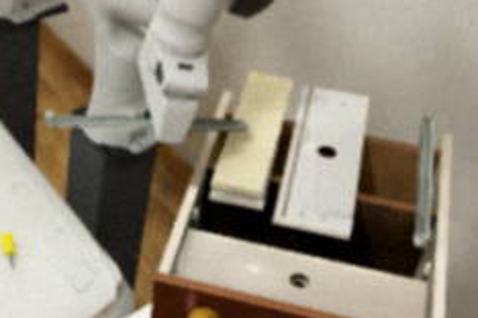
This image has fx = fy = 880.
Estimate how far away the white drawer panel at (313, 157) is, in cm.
132.6
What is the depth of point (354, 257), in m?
1.40
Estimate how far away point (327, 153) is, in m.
1.40
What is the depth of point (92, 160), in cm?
189.6
